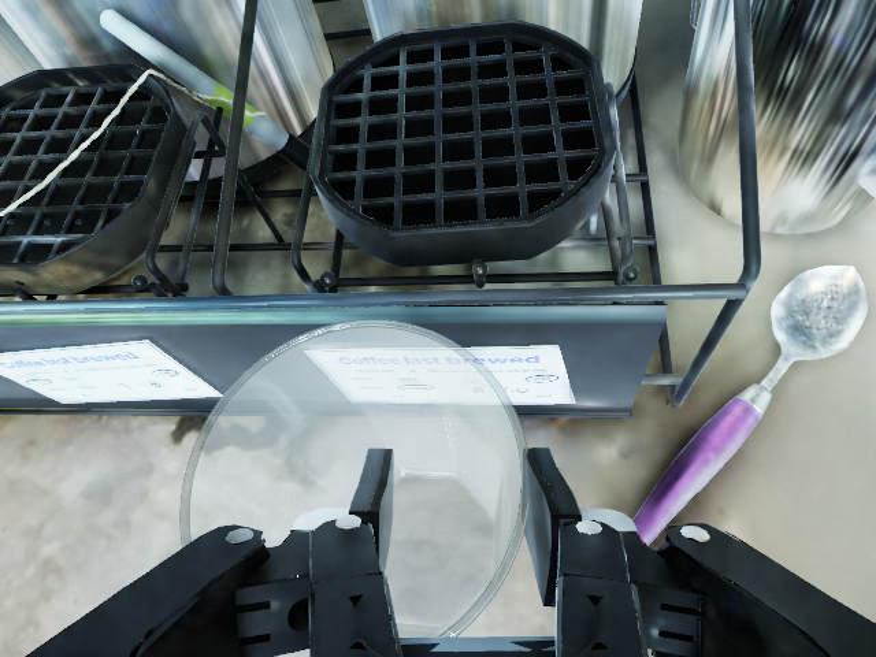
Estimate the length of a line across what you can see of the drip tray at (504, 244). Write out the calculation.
True size ≈ 10.9 cm
Edge pixels: (311, 161), (612, 129)
Apparent size = sqrt((612 - 311)^2 + (161 - 129)^2) = 303 px
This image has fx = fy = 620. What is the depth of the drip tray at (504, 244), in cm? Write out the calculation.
Distance = focal length * true size / apparent size = 620 * 10.9 / 303 = 22.3 cm
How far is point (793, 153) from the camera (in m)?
0.256
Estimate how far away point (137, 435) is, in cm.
30.9
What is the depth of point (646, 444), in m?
0.270
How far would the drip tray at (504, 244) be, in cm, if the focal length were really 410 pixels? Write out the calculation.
Distance = focal length * true size / apparent size = 410 * 10.9 / 303 = 14.7 cm
